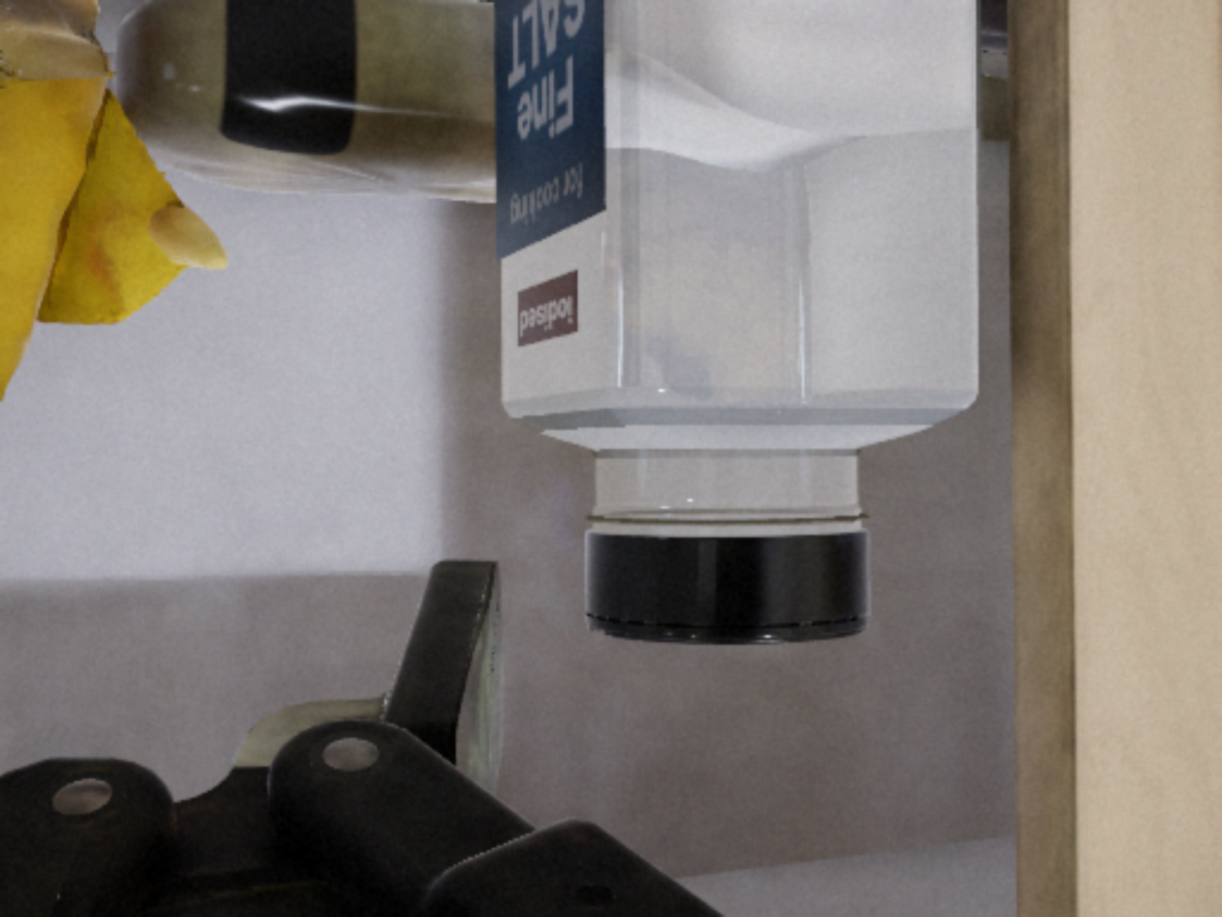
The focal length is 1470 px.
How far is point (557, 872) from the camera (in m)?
0.089
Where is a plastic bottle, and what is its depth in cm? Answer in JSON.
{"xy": [681, 311], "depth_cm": 24.5}
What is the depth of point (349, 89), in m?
0.394
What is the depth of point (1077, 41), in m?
0.267
